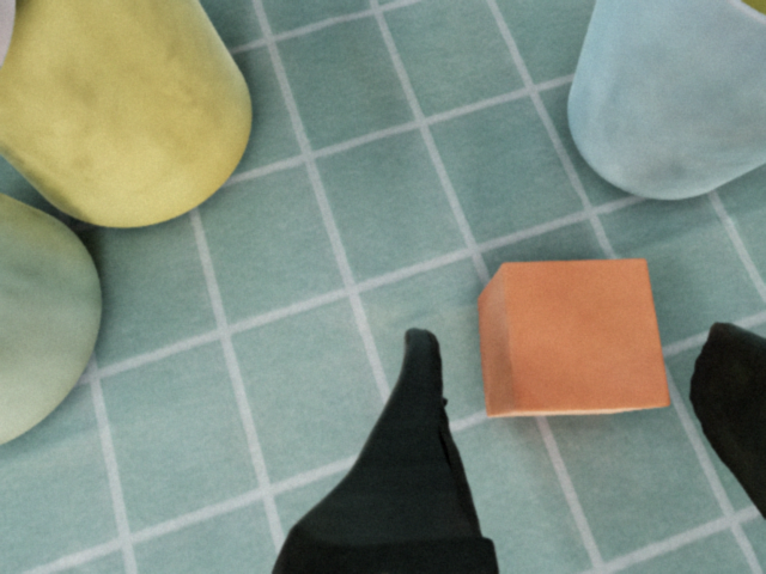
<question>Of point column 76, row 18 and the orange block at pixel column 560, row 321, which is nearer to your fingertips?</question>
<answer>The orange block at pixel column 560, row 321</answer>
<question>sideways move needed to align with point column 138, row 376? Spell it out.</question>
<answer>Left: one hundred twelve millimetres</answer>
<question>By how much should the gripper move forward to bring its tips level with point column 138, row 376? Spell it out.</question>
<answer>Thirty millimetres</answer>
